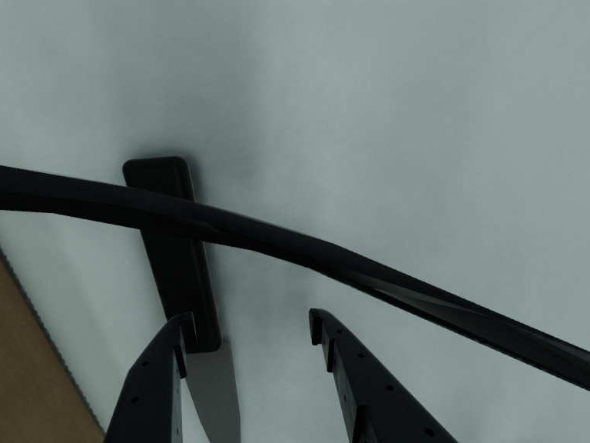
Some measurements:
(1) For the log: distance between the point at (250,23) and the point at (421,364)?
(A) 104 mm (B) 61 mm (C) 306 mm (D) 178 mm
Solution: (D) 178 mm
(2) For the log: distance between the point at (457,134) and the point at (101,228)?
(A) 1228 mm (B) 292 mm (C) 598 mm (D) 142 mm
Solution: (D) 142 mm
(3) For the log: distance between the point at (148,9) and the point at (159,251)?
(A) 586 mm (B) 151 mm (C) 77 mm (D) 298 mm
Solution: (C) 77 mm
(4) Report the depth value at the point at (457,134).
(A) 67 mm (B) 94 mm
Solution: (B) 94 mm
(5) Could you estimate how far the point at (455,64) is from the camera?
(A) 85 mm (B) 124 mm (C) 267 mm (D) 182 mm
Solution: (A) 85 mm
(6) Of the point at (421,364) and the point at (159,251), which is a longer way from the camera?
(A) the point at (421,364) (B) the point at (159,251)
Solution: (A) the point at (421,364)
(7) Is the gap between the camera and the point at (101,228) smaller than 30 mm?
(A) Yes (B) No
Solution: (B) No
